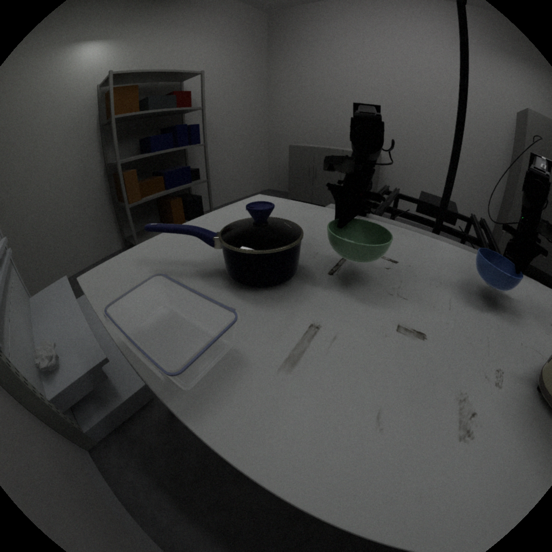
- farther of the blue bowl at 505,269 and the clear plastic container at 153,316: the blue bowl
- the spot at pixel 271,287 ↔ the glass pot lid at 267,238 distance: 9.8 cm
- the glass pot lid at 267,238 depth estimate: 42.1 cm
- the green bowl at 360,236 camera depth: 50.4 cm
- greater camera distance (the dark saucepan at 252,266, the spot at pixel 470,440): the dark saucepan at 252,266
